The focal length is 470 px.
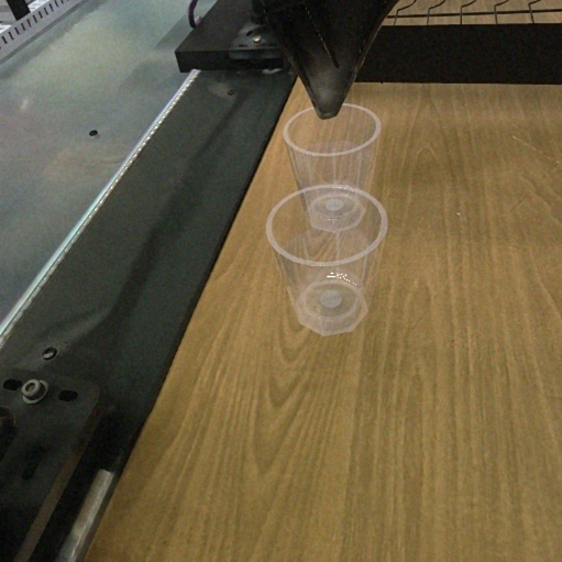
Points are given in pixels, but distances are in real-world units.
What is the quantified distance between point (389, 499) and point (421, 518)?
1.6 centimetres

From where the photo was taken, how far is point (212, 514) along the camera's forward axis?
0.746 feet

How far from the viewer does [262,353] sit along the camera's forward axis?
0.285m

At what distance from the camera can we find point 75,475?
0.789ft

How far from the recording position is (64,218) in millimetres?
402

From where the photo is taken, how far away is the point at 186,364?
0.938 feet

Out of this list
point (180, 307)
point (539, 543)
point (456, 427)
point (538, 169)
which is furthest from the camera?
point (538, 169)

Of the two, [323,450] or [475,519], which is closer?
[475,519]

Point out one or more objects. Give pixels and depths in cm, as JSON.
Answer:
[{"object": "black wire dish rack", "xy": [418, 48], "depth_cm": 40.7}, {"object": "clear cup", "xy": [346, 245], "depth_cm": 29.0}]

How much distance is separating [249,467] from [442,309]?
0.490ft

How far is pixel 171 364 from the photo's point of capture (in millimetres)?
287

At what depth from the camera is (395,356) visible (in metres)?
0.272

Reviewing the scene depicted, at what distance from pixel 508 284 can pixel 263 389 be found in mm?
169

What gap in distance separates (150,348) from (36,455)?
8.8cm

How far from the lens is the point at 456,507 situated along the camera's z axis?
21.7cm

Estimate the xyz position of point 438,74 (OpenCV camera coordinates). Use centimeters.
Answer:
(14.1, -18.5, 41.9)

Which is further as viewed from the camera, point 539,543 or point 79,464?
point 79,464

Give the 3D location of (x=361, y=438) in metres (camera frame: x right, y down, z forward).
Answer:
(0.042, 0.082, 0.243)
